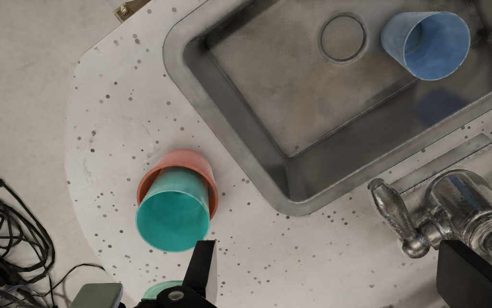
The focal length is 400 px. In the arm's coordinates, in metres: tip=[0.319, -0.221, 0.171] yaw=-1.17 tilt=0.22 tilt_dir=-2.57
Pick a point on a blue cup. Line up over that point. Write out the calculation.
Blue cup: pixel (441, 37)
Spot straight below the gripper: (272, 94)
Offset right in the picture: about 0.132 m
Offset up in the picture: about 0.053 m
Picture right, in the arm's axes = (cos(yaw), sin(yaw)) = (cos(-1.17), sin(-1.17)) = (0.390, -0.921)
Picture up, in the arm's axes = (-sin(yaw), cos(yaw)) = (0.921, 0.390)
Move = offset right * picture right + offset up * picture up = 0.132 * (0.390, -0.921) + 0.053 * (0.921, 0.390) = (0.100, -0.101) m
Goal = tip + move = (0.319, -0.221) + (0.100, -0.101) = (0.419, -0.322) m
Length of the move = sqrt(0.100^2 + (-0.101)^2) = 0.142 m
Lined up before moving (within 0.02 m)? 0.142 >= 0.02, so no
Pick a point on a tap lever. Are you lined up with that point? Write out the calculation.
Tap lever: pixel (412, 246)
Spot straight below the gripper: (272, 94)
Offset right in the picture: about 0.095 m
Offset up in the picture: about -0.084 m
Picture right, in the arm's axes = (cos(yaw), sin(yaw)) = (cos(-1.17), sin(-1.17)) = (0.390, -0.921)
Picture up, in the arm's axes = (-sin(yaw), cos(yaw)) = (0.921, 0.390)
Move = offset right * picture right + offset up * picture up = 0.095 * (0.390, -0.921) + (-0.084) * (0.921, 0.390) = (-0.040, -0.120) m
Goal = tip + move = (0.319, -0.221) + (-0.040, -0.120) = (0.279, -0.341) m
Length of the move = sqrt((-0.040)^2 + (-0.120)^2) = 0.126 m
Lined up (within 0.02 m)? 0.126 >= 0.02, so no
